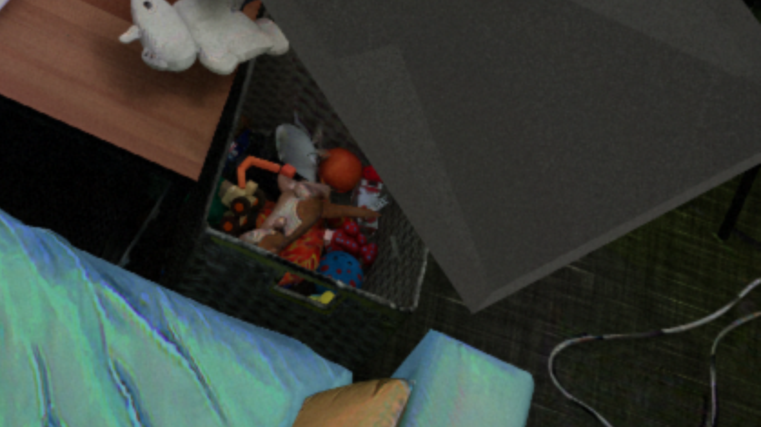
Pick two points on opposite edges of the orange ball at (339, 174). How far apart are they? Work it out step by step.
Actual span ≈ 7.6 cm
Edge pixels: (339, 147), (339, 192)
Apparent span = 192 − 147 = 45 px
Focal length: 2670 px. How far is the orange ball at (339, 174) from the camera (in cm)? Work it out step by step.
Distance from the camera = focal length × actual span / apparent span = 2670 × 7.6 / 45 = 450.9 cm
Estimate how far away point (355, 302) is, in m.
4.134
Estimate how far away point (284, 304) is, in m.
4.185
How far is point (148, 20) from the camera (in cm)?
394.6
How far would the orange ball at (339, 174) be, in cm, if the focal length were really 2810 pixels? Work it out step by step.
Distance from the camera = focal length × actual span / apparent span = 2810 × 7.6 / 45 = 474.6 cm
